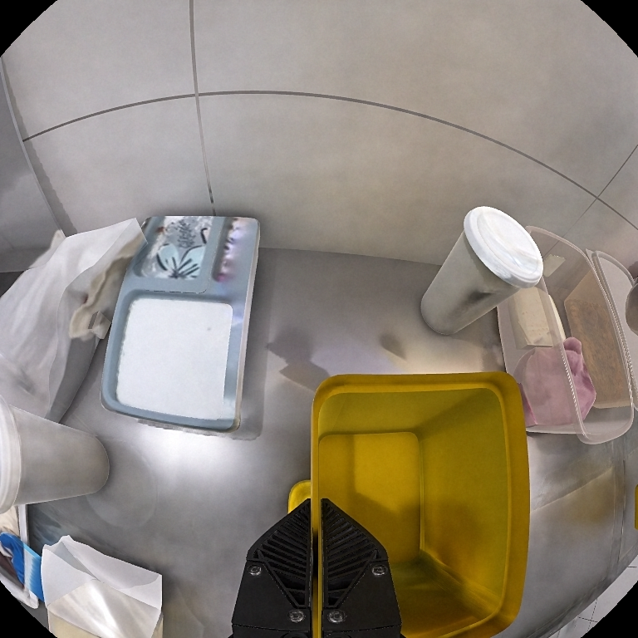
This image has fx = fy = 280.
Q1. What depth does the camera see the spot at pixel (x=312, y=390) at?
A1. roughly 25.7cm

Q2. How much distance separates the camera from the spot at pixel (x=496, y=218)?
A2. roughly 20.9cm

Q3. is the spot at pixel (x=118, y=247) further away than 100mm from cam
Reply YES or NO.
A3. YES

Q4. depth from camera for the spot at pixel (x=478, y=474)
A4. roughly 13.7cm

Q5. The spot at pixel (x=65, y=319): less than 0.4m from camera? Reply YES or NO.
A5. YES

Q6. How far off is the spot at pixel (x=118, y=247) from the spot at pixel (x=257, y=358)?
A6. roughly 17.0cm

